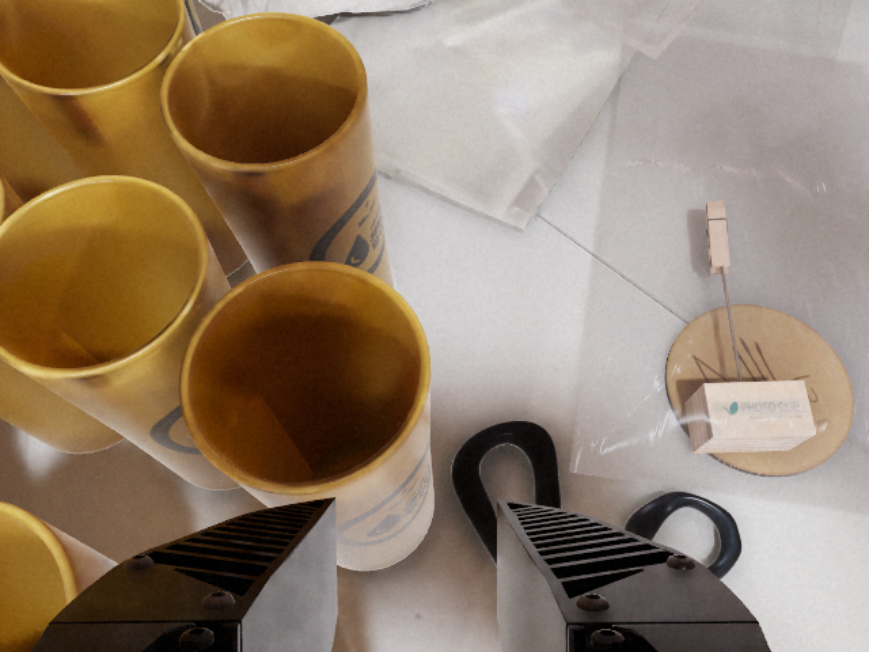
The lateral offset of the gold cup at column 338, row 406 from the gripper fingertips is 3.3 cm to the left.
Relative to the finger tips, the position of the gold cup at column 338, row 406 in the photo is higher.
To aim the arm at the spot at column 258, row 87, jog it 6.1 cm to the left and 13.2 cm up.
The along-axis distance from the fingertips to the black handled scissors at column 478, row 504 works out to 16.2 cm.
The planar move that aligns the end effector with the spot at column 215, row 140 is 7.6 cm to the left and 11.3 cm up.
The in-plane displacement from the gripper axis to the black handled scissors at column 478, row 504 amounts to 2.1 cm to the right and 2.7 cm down.
